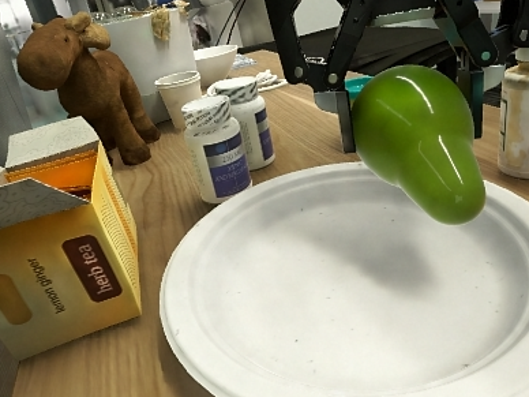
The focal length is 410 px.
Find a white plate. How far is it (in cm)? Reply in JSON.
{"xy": [248, 296], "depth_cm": 23.7}
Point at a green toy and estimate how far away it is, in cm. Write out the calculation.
Position in the image: (405, 137)
Opposite edges: (401, 65), (429, 215)
Size in pixels = √((429 - 401)² + (215 - 65)²) = 153 px
Actual size ≈ 8.0 cm
Depth = focal length · actual size / size in pixels = 410 · 8.0 / 153 = 21.4 cm
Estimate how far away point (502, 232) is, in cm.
23.1
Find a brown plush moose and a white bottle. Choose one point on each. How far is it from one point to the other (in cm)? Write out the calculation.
Brown plush moose: pixel (124, 119), depth ≈ 44.8 cm
White bottle: pixel (216, 146), depth ≈ 32.1 cm
Gap in the image plane ≈ 12.2 cm
Depth gap = 44.8 - 32.1 = 12.7 cm
Total distance = √(gap in the image plane² + depth gap²) = √(12.2² + 12.7²) = 17.6 cm
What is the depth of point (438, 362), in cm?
17.9
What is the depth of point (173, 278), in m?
0.23
